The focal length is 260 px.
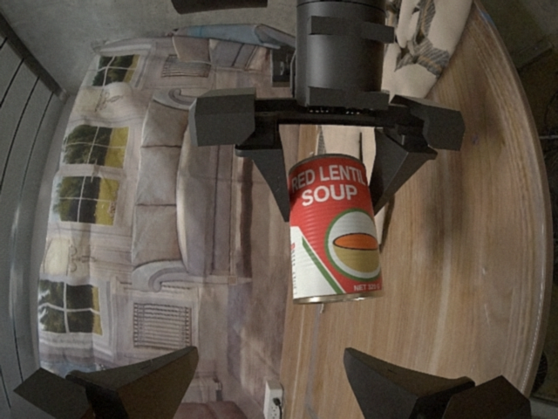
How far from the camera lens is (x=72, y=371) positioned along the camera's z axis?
63 mm

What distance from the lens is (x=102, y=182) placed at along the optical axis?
2.290 feet

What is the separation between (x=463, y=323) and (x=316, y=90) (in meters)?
0.24

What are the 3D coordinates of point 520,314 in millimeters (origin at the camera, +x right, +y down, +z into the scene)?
(194, 84, 131)

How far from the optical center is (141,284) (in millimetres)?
699

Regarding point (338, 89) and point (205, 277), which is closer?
point (338, 89)

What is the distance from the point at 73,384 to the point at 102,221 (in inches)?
31.11

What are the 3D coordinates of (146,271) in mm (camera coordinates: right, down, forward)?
(-406, 190, 707)

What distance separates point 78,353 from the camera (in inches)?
22.89

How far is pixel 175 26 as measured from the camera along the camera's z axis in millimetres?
889

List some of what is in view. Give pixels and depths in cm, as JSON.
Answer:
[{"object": "can", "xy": [332, 267], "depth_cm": 15.4}, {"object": "white power outlet box", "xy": [273, 407], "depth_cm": 66.2}]

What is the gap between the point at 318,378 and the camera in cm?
47.5

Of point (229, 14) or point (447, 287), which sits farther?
point (229, 14)

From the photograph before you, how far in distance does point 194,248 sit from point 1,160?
131.5 centimetres

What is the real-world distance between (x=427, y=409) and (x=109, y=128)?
1.02 metres

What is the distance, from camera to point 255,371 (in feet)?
2.40

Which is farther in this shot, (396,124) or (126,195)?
(126,195)

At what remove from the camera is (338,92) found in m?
0.13
